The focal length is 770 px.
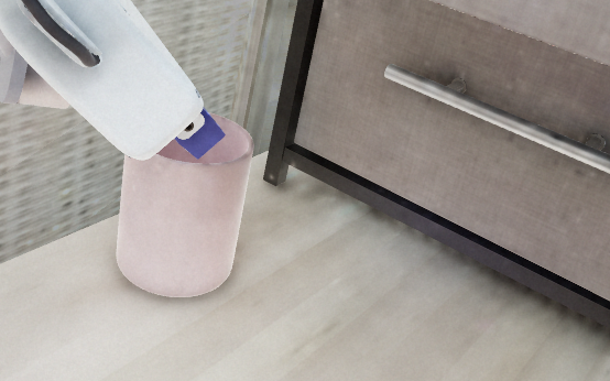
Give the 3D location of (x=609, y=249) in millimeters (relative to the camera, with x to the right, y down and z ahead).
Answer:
(197, 38, 504)

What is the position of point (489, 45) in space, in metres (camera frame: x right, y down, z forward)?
(0.120, -0.095, 0.505)

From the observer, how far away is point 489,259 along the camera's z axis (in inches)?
21.77

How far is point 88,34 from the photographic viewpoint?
0.258 m

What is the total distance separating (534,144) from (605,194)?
54 millimetres

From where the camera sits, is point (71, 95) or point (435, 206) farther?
point (435, 206)

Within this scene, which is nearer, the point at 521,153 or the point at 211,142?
the point at 211,142

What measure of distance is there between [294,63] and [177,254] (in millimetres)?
197

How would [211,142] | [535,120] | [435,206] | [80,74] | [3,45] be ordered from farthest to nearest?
1. [435,206]
2. [535,120]
3. [211,142]
4. [3,45]
5. [80,74]

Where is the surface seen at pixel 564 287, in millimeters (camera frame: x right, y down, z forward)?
(176, 66, 528)

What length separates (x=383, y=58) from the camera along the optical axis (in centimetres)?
55.3

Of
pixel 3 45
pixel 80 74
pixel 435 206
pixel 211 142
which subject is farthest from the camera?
pixel 435 206

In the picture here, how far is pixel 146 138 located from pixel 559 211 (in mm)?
325

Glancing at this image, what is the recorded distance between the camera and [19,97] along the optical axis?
33.6 centimetres

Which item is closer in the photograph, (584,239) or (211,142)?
(211,142)

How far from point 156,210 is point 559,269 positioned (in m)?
0.273

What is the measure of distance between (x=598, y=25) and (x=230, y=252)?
292 mm

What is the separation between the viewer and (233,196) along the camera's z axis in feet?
1.540

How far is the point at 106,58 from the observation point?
0.263 meters

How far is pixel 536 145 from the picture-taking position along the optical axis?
50.9 centimetres

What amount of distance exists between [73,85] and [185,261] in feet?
0.739

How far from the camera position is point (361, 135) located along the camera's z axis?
0.585 metres

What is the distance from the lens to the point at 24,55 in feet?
0.840
